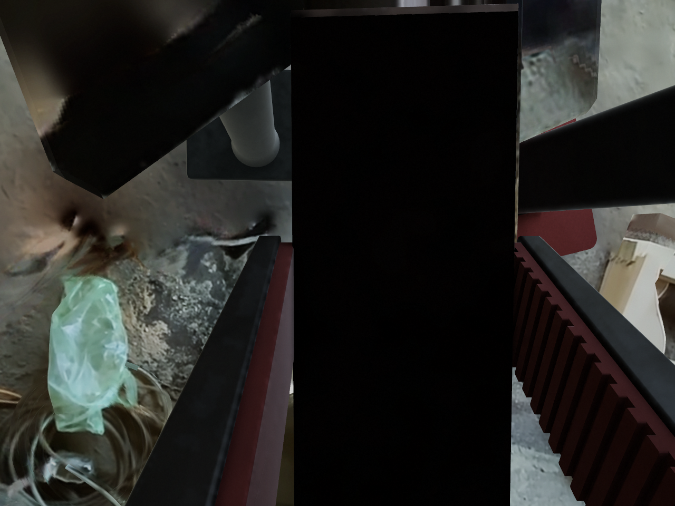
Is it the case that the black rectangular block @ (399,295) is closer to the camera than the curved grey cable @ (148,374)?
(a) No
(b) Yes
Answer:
b
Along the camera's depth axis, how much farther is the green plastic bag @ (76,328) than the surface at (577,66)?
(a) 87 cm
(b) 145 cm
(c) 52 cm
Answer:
a
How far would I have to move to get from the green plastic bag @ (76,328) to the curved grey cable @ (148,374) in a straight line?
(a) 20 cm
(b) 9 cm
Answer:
a
